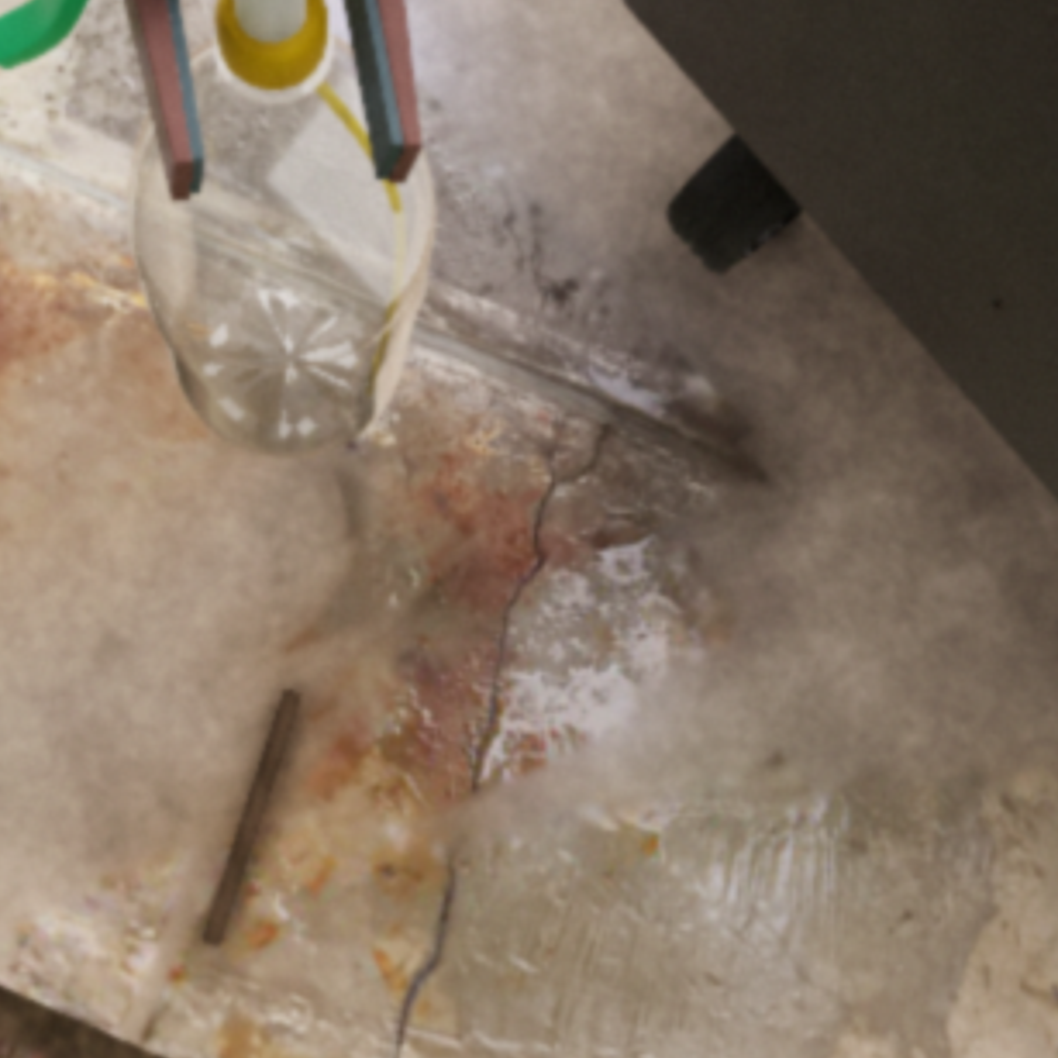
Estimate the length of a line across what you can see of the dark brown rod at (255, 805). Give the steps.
Physical span ≈ 13.3 cm
Opposite edges: (210, 943), (292, 693)
Span in the image = √((292 - 210)² + (943 - 693)²) = 263 px
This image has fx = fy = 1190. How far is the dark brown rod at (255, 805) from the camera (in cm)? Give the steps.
Distance from the camera = focal length × physical span / span in the image = 1190 × 13.3 / 263 = 60.2 cm
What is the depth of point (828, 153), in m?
0.447
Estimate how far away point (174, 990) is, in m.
0.615
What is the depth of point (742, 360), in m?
0.680
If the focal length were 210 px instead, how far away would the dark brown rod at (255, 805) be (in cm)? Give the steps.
Distance from the camera = focal length × physical span / span in the image = 210 × 13.3 / 263 = 10.6 cm
